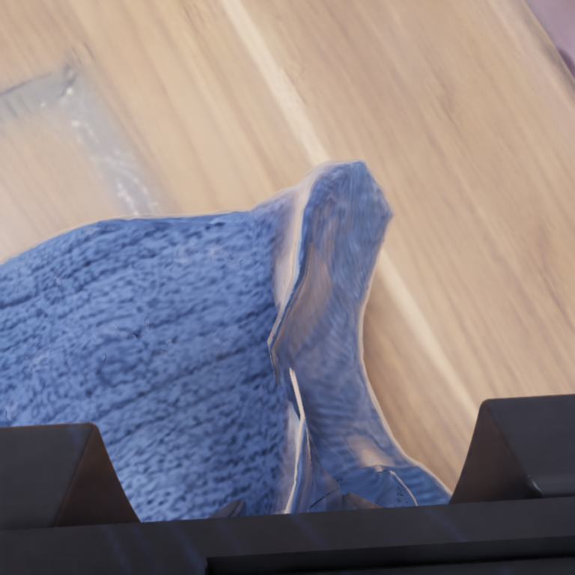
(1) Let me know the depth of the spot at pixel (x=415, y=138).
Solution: Approx. 0.361 metres.
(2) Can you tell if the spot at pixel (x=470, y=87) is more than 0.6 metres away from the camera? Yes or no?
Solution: No.
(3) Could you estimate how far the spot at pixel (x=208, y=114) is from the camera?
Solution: Approx. 0.332 metres.
